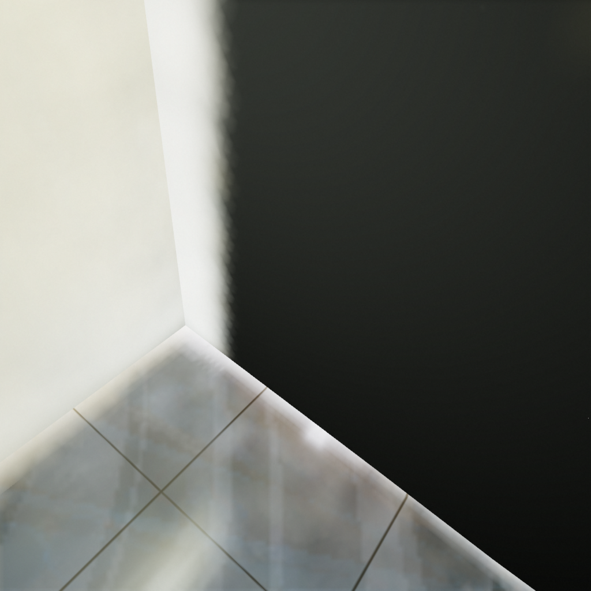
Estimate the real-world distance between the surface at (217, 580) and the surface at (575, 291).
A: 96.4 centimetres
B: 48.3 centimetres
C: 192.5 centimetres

A

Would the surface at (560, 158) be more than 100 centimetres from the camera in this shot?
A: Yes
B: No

B

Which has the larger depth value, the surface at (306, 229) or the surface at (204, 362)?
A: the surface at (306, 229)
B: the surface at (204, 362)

B

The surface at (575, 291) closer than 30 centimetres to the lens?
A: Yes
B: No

B

